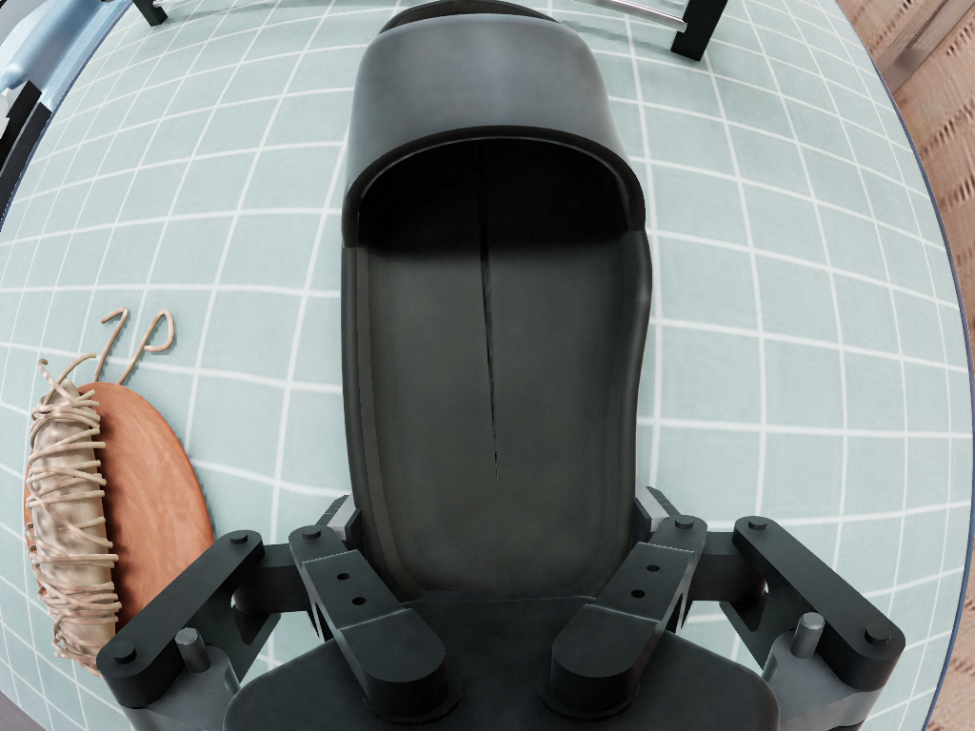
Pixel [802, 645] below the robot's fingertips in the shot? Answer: Yes
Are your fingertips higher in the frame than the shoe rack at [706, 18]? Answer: No
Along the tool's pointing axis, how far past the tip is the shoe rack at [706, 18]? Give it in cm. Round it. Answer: 5 cm
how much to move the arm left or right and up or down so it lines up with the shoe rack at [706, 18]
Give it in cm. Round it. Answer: Right by 11 cm / up by 22 cm
